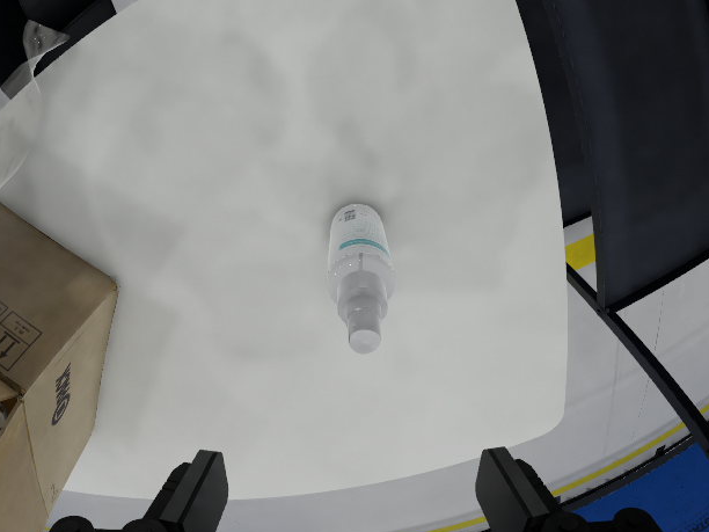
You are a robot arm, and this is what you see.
Prompt: in the picture how much farther away the surface at [454, 191] is than the white spray bottle near [356, 249]
Response: Approx. 7.0 centimetres

Prompt: How far away does the surface at [428, 410] sit from the point where this was shot?
Response: Approx. 39.2 centimetres

Prompt: How far is the surface at [67, 28] from where the picture was taken?
Response: Approx. 47.2 centimetres

Prompt: Which one is deeper in the image, the surface at [389, 418] or the surface at [543, 464]?
Response: The surface at [543, 464]

Prompt: Camera-to-surface at [417, 303] range?
Response: Approx. 32.5 centimetres

Prompt: what is distance between the white spray bottle near [356, 249] and the surface at [389, 418]
Response: Approx. 26.1 centimetres

